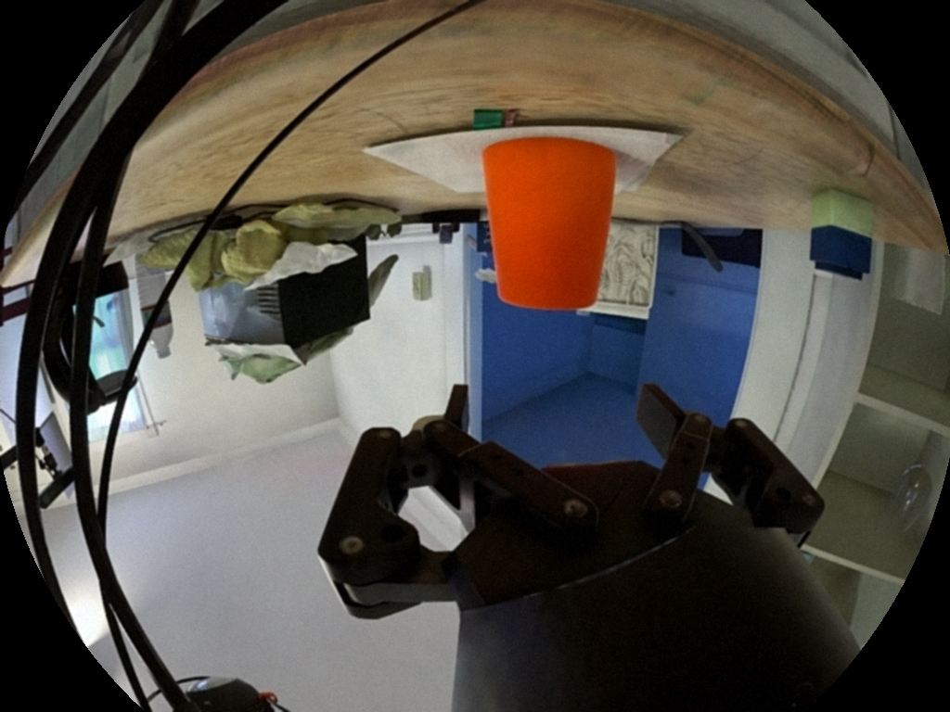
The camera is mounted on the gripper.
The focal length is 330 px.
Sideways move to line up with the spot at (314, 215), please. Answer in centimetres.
Left: 20.3 centimetres
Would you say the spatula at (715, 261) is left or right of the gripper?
Right
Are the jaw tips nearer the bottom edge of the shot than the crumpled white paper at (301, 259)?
Yes
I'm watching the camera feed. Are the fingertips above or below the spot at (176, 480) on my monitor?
Above
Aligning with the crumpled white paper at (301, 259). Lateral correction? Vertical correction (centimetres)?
Left: 23.6 centimetres and up: 6.6 centimetres
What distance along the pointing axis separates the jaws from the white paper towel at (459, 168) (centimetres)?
7.4 centimetres
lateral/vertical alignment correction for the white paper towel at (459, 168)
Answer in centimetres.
Left: 5.3 centimetres and up: 12.5 centimetres
